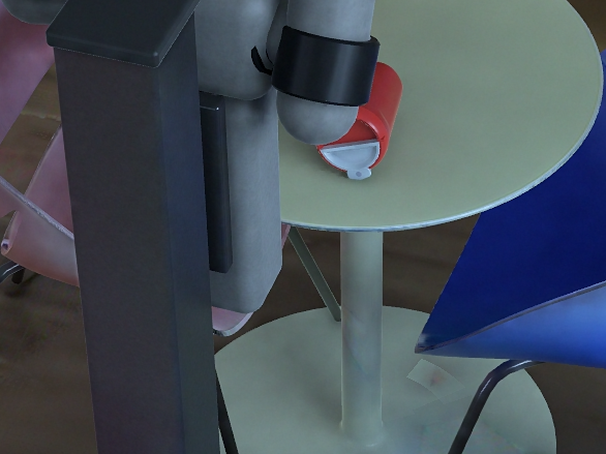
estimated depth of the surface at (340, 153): 9.3 feet
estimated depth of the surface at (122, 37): 7.1 feet
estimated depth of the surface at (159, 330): 7.8 feet
